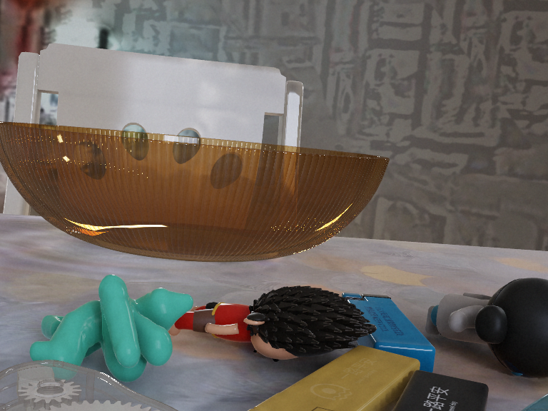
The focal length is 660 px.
From the viewpoint of this photo, point x=114, y=90 is 0.86 m away.
From the viewpoint of this photo, the amber bowl @ x=275, y=220 is 0.37 m away.
From the viewpoint of this photo, the teal green toy @ x=85, y=327 is 0.21 m away.
From the viewpoint of this photo, point x=73, y=332 is 0.20 m away.
From the viewpoint of this photo, point x=501, y=288 is 0.26 m away.
From the viewpoint of this photo, point x=155, y=118 is 0.87 m away.
Of point x=59, y=322 and point x=155, y=57, the one in front from the camera's view is point x=59, y=322.
The Euclidean distance from the amber bowl @ x=275, y=220 to the teal green toy @ x=85, y=327 measures 0.17 m.
